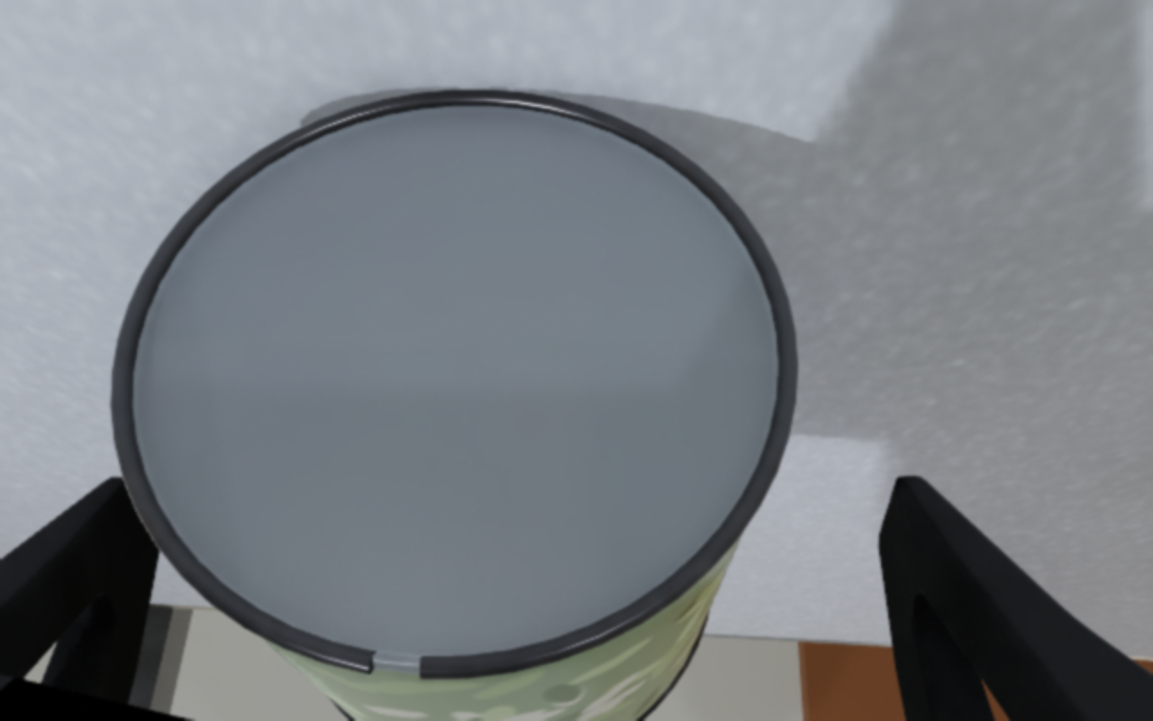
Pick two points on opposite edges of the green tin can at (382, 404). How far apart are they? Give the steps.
Real size ≈ 7.3 cm
Endpoints: (110, 404), (795, 404)
Size in pixels = 795 − 110 = 685 px
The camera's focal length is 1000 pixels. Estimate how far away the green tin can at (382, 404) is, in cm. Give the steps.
Distance = focal length × real size / size in pixels = 1000 × 7.3 / 685 = 10.7 cm
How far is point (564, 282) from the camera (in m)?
0.12
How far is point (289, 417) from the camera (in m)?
0.11
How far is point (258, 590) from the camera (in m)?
0.10
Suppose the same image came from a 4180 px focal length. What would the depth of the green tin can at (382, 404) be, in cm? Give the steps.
Distance = focal length × real size / size in pixels = 4180 × 7.3 / 685 = 44.5 cm
